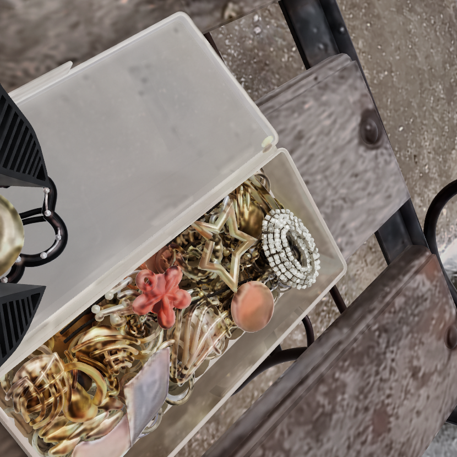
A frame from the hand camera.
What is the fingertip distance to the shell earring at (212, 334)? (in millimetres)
About 120 mm
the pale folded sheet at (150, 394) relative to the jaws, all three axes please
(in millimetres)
Right: 21 mm; down: 61 mm; forward: 75 mm
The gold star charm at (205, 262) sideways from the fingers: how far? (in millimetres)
Right: 37 mm
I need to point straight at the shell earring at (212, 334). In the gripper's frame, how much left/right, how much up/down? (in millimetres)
Right: 39 mm; down: 43 mm
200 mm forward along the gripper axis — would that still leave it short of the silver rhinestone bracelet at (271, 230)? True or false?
False
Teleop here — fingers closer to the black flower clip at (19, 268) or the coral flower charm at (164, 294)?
The black flower clip
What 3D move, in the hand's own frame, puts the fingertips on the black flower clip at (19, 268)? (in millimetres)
Left: 15 mm; down: 12 mm; forward: 38 mm
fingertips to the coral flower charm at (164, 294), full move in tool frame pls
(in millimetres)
Right: 25 mm; down: 23 mm; forward: 77 mm
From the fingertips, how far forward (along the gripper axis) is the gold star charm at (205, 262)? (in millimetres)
About 96 mm
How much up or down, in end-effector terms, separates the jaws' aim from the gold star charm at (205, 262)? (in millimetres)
Down: 11 mm
